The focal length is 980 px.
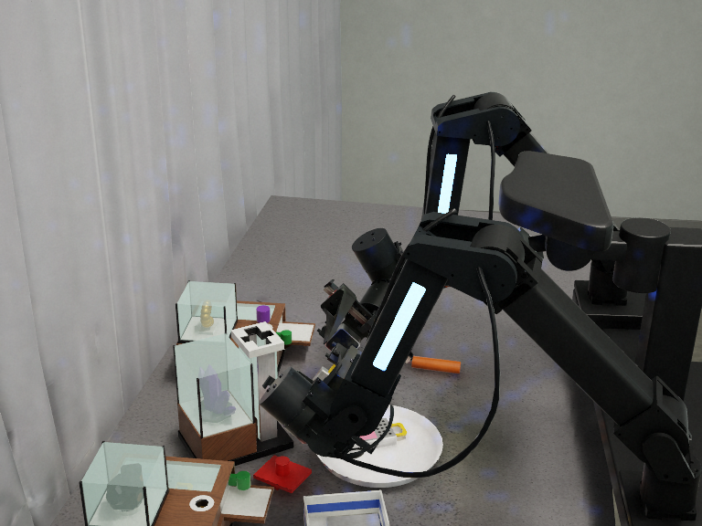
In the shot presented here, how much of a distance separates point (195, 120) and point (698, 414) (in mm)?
1063

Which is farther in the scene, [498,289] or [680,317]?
[680,317]

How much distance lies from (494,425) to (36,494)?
0.671m

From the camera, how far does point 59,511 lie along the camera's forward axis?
1.313 meters

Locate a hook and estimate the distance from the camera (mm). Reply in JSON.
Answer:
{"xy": [419, 364], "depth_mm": 1628}

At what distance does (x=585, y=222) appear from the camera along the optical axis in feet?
3.693

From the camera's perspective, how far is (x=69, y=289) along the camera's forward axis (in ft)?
4.404

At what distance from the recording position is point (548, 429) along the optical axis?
4.888 feet

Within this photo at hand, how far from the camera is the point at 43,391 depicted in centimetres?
130.1

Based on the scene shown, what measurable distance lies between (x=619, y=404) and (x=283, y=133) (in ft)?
5.521

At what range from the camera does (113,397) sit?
60.50 inches

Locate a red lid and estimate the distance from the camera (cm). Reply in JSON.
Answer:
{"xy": [282, 472], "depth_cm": 135.3}

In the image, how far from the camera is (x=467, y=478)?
1.383 meters

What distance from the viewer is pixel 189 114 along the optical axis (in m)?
1.768

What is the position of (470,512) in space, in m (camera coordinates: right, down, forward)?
(0.161, 0.337, 1.319)

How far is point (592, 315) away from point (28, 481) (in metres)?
0.858

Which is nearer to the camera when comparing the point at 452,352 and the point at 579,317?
the point at 579,317

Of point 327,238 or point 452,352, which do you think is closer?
point 452,352

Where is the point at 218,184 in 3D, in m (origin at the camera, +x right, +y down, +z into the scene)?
(-0.269, -0.159, 1.996)
